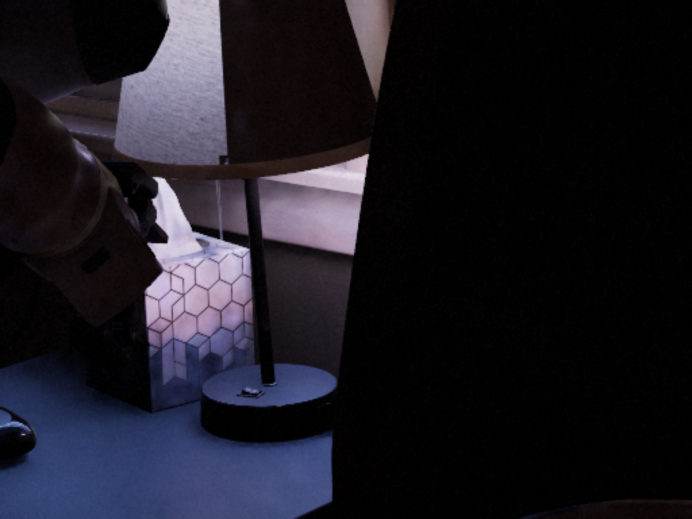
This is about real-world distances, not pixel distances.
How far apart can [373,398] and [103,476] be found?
11.73 inches

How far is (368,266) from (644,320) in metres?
0.228

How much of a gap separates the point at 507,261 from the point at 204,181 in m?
0.648

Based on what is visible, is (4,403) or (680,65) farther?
(4,403)

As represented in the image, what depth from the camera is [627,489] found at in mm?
1295

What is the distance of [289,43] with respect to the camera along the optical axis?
1569 mm

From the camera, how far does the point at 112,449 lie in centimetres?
167.6

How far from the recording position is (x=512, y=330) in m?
1.357

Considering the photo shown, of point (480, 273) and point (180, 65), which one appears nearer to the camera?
point (480, 273)

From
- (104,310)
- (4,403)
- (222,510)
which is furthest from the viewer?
(4,403)

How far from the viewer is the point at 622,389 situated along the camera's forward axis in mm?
1298

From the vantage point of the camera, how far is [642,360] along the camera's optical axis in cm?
128.8

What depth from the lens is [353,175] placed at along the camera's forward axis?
1.793 meters

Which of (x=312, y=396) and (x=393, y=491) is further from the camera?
(x=312, y=396)

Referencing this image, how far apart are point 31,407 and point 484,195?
1.912 feet

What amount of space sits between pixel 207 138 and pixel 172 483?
27.5cm

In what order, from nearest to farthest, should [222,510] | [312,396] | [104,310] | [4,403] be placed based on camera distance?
1. [104,310]
2. [222,510]
3. [312,396]
4. [4,403]

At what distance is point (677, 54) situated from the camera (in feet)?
4.228

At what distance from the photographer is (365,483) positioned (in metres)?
1.433

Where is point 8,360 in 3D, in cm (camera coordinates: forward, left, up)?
(224.1, 37.6, -11.2)

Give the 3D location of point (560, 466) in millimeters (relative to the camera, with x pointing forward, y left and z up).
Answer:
(1330, -142, -137)

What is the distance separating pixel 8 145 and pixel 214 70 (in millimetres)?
340

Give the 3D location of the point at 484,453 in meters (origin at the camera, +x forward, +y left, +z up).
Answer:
(1.372, -0.094, -0.132)
